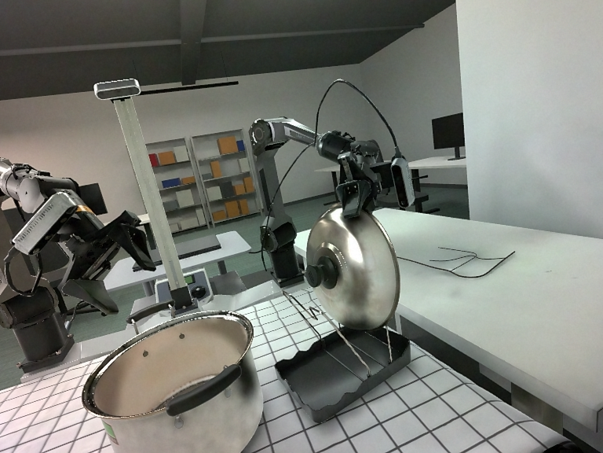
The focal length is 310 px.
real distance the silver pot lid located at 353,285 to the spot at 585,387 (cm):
32.7
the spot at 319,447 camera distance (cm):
40.0
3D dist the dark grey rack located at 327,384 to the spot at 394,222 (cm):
96.7
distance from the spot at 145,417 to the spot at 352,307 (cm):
29.0
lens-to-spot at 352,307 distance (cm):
47.0
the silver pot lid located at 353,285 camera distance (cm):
45.6
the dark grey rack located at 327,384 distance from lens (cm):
50.0
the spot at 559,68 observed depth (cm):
86.2
